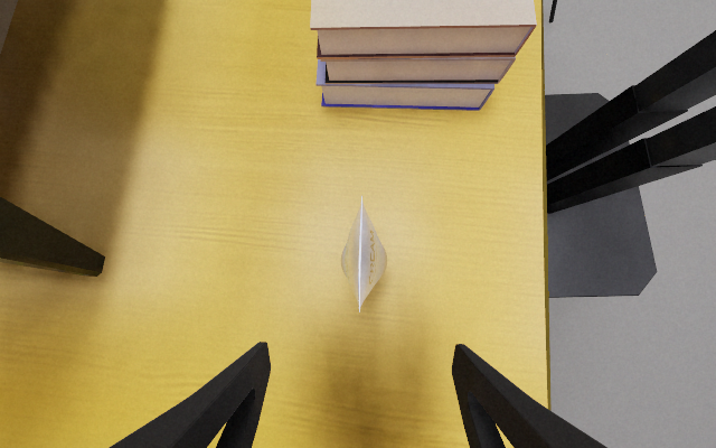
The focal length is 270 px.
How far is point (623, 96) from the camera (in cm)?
46.2
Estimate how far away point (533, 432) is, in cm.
5.7
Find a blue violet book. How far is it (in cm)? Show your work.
Location: (348, 96)
Endpoints: (316, 82), (483, 106)
Apparent size = sqrt((483 - 316)^2 + (106 - 82)^2) = 169 px
Physical size ≈ 16.9 cm
Depth = focal length * physical size / apparent size = 270 * 16.9 / 169 = 27.0 cm
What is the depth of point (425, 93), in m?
0.261
